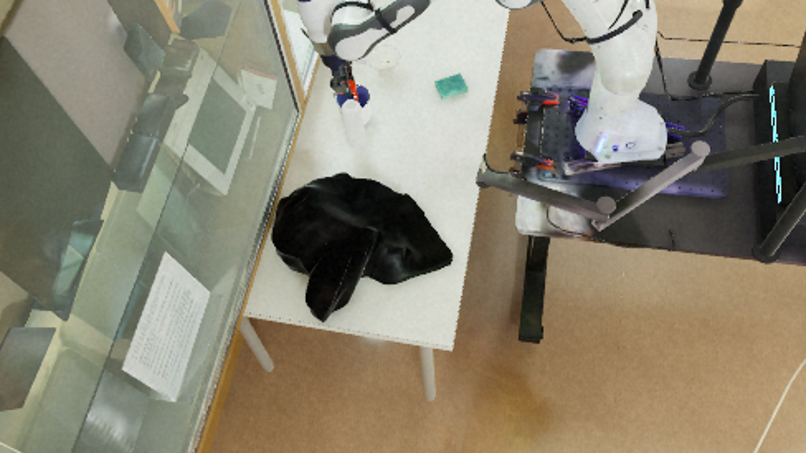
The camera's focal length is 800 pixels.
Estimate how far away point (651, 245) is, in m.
1.92
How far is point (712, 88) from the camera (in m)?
2.13
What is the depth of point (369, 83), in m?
2.36
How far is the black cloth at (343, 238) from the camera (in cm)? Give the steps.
Actual span: about 38.5 cm
Edge pixels: (287, 264), (419, 205)
Span in pixels = sqrt((419 - 287)^2 + (264 - 205)^2) = 145 px
Depth = focal length * actual span / span in pixels = 800 * 38.5 / 145 = 212.4 cm
